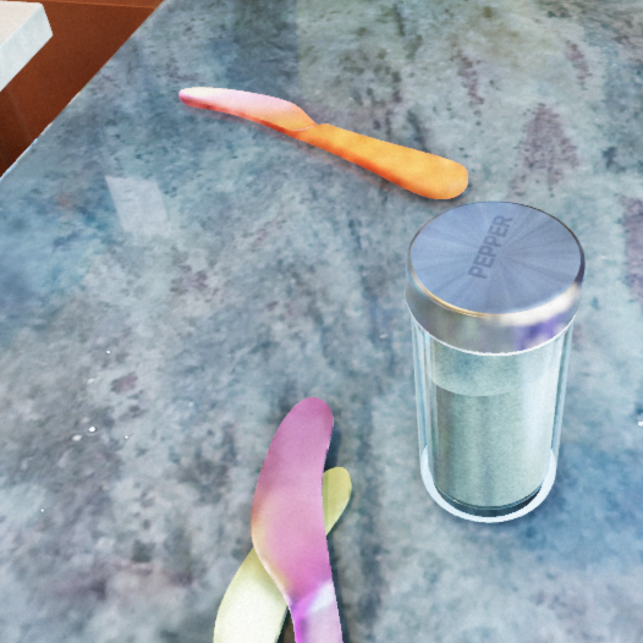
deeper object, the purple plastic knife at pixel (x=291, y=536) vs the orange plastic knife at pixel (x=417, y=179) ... the orange plastic knife
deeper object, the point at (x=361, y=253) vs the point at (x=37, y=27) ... the point at (x=37, y=27)
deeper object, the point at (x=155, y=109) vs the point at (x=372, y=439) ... the point at (x=155, y=109)
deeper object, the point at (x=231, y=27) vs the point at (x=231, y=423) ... the point at (x=231, y=27)
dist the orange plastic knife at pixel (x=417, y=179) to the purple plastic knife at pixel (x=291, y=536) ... 0.188 m
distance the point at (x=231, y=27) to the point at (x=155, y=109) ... 0.091 m
